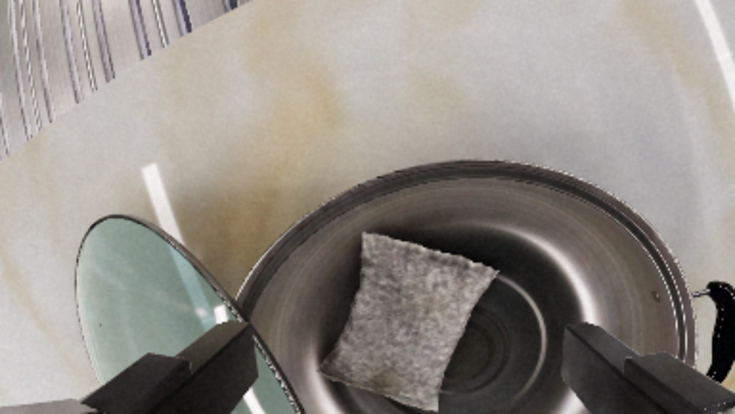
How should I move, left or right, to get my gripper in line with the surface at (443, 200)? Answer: right
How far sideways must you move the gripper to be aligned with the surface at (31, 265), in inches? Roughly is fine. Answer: 14 inches to the left
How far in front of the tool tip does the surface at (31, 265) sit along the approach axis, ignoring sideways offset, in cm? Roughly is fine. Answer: 18 centimeters
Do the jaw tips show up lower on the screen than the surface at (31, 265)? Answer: yes
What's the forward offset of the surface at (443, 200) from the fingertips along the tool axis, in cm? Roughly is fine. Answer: 15 centimeters
